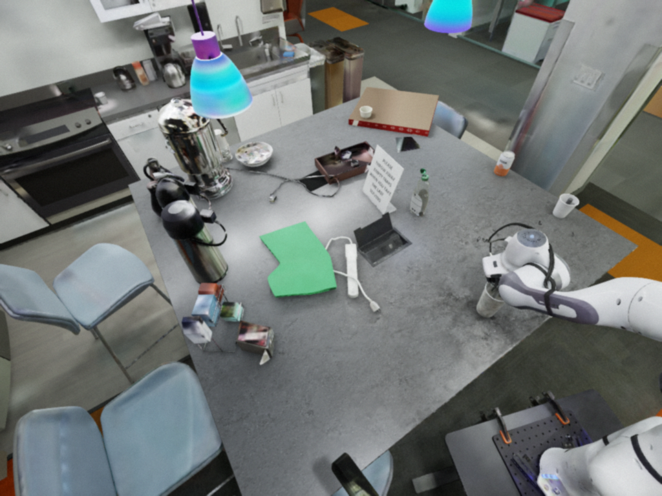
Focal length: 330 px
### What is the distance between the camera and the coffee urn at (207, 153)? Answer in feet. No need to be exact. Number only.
5

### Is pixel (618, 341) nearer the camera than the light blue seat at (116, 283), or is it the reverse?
light blue seat at (116, 283)

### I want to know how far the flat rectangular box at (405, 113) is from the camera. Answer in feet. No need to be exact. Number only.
7

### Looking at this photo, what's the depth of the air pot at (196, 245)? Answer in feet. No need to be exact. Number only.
4

